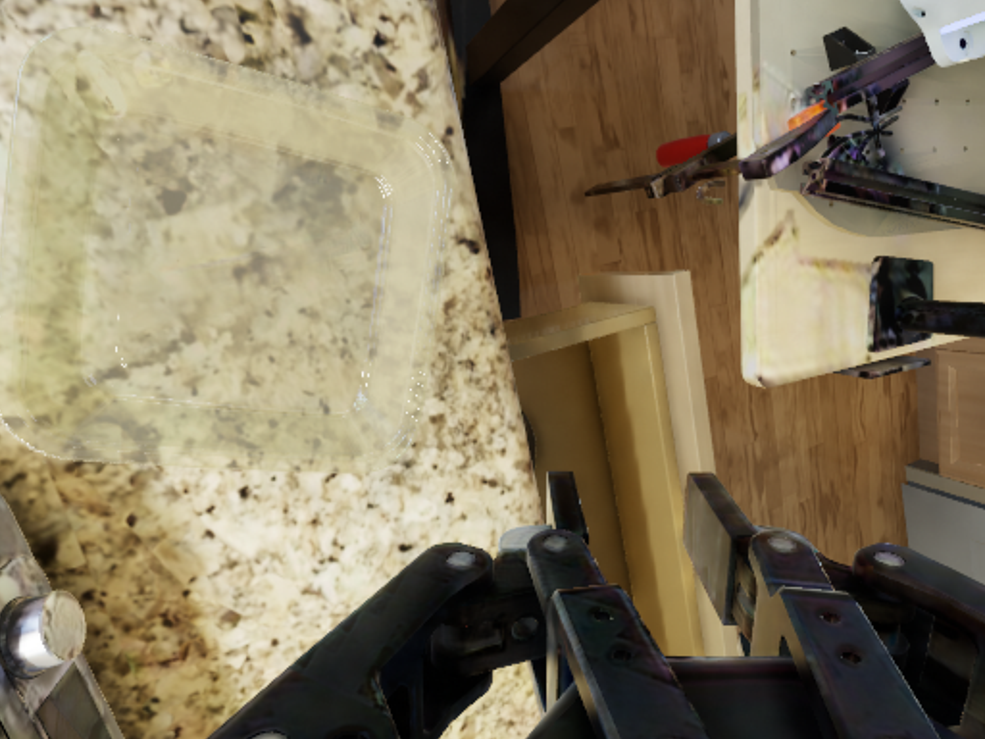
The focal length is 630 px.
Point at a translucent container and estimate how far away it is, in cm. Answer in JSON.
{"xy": [176, 191], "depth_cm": 29.2}
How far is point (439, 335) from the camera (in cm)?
36.1
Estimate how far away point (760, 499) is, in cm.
173.7
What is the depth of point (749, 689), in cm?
8.8
